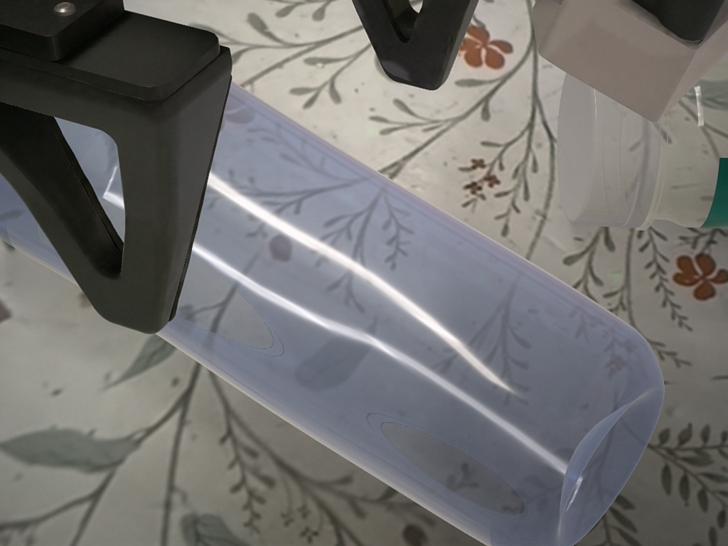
Based on this photo, what's the distance between point (697, 238) and point (650, 242)? Measure in cm. Number only.
1.2
Can you tell how far point (384, 92) is from the camera? Measure in cm. Number only.
68.3
how far away is point (648, 503) from point (148, 490)
Measure in cm. Number only.
10.9
